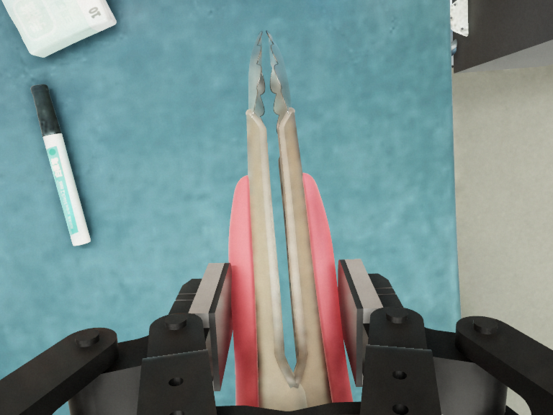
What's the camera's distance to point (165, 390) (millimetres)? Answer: I'd estimate 81 mm.
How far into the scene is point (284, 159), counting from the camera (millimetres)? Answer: The camera is 185 mm from point (284, 159).
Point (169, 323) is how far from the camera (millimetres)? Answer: Close to 111 mm.
